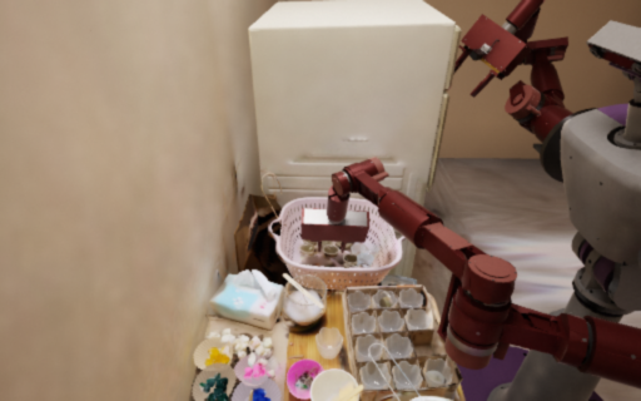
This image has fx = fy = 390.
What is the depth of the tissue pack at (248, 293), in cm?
83.6
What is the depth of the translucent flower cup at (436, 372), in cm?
72.2
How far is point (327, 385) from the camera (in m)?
0.686
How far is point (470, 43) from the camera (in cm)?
106.1
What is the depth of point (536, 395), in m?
1.017
